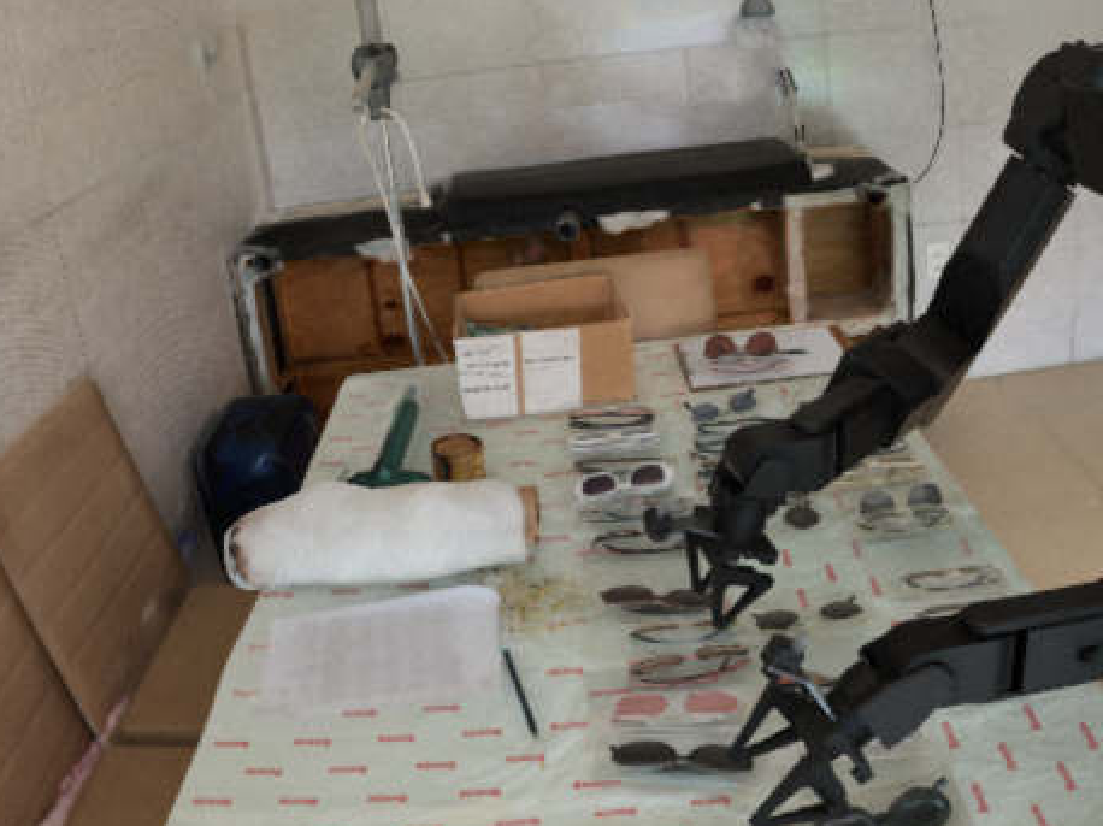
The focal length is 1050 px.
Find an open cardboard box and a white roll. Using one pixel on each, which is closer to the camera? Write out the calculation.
Open cardboard box: at (564, 355), depth: about 179.3 cm
White roll: at (437, 521), depth: about 136.3 cm
Depths: 136.3 < 179.3
Answer: white roll
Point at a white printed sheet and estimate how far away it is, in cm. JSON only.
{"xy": [461, 653], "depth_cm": 120.1}
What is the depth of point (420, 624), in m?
1.268
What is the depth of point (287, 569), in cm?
137.1
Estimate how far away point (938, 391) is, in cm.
113.7
